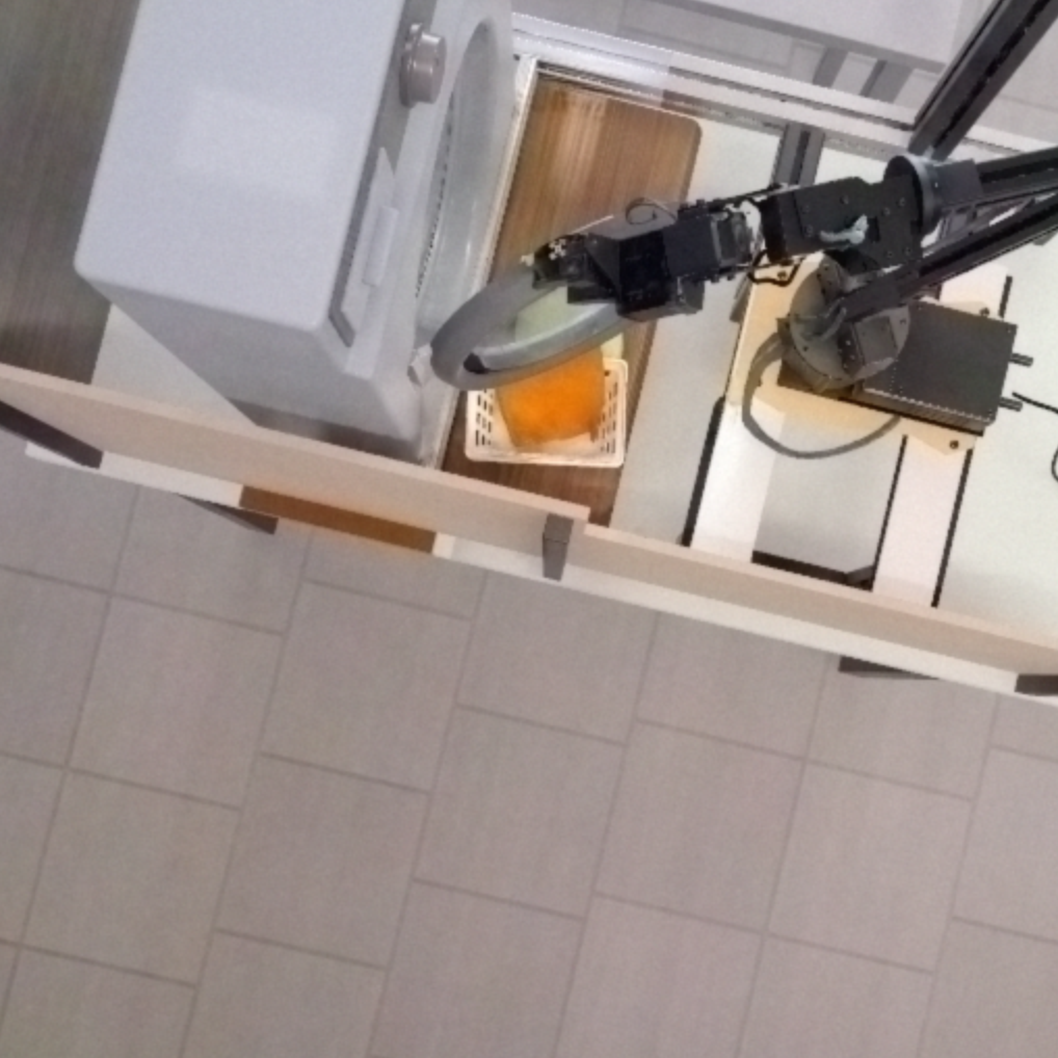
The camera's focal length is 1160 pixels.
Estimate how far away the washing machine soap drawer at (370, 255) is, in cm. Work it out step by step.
Actual span ≈ 10.4 cm
Edges: (352, 330), (392, 170)
Span in the image = √((392 − 352)² + (330 − 170)²) = 165 px
Depth = focal length × actual span ÷ span in the image = 1160 × 10.4 ÷ 165 = 73.1 cm
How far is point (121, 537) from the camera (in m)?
1.981
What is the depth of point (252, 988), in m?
1.963
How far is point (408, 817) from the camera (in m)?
1.981
